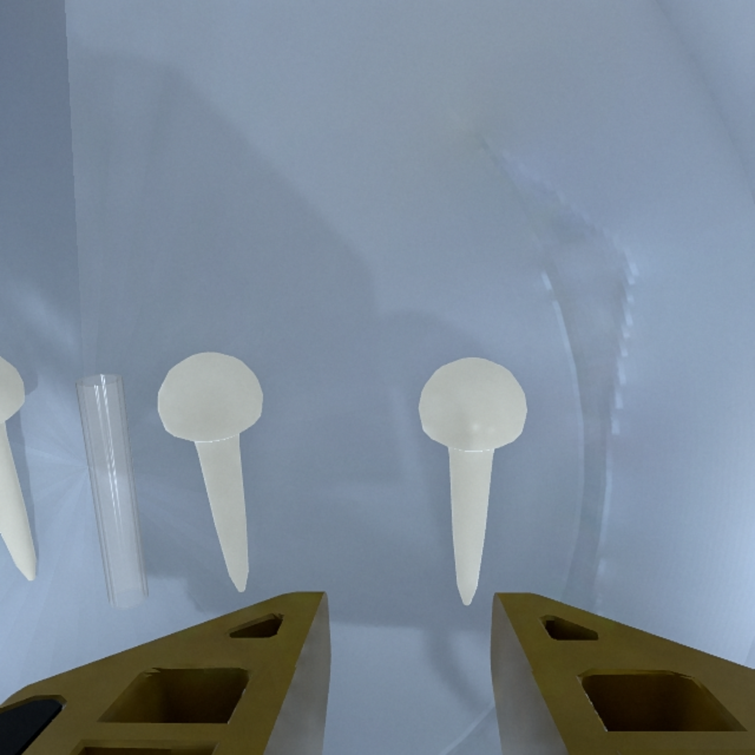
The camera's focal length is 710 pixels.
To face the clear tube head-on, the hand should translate 1.9 inches left and 0.6 inches up.
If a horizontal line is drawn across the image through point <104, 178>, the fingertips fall below it.
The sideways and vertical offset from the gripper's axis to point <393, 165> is 0.1 inches left and 2.0 inches up.
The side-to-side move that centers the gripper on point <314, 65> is 0.5 inches left.
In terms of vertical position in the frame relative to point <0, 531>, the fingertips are further down.
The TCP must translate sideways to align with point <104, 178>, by 1.8 inches left.
